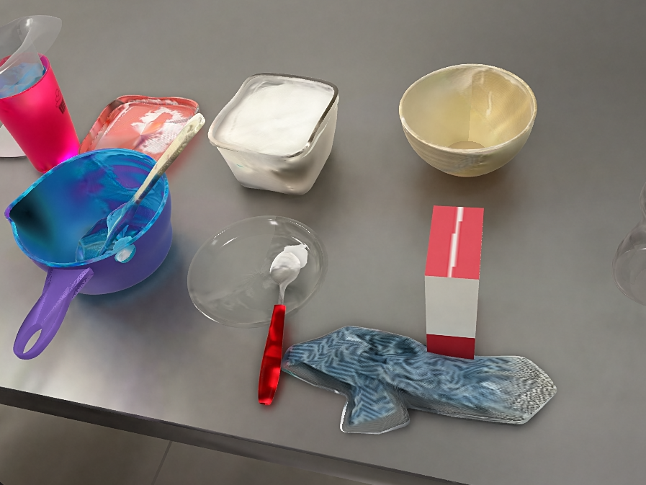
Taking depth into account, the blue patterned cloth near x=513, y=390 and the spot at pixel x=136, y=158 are four hundred fifty-four millimetres apart.
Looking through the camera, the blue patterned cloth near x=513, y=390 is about five hundred eighty-eight millimetres away.
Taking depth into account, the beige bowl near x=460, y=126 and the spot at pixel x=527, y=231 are one hundred sixty-five millimetres apart.
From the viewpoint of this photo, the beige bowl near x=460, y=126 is eight hundred fourteen millimetres away.
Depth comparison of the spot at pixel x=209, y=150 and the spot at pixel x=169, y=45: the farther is the spot at pixel x=169, y=45.
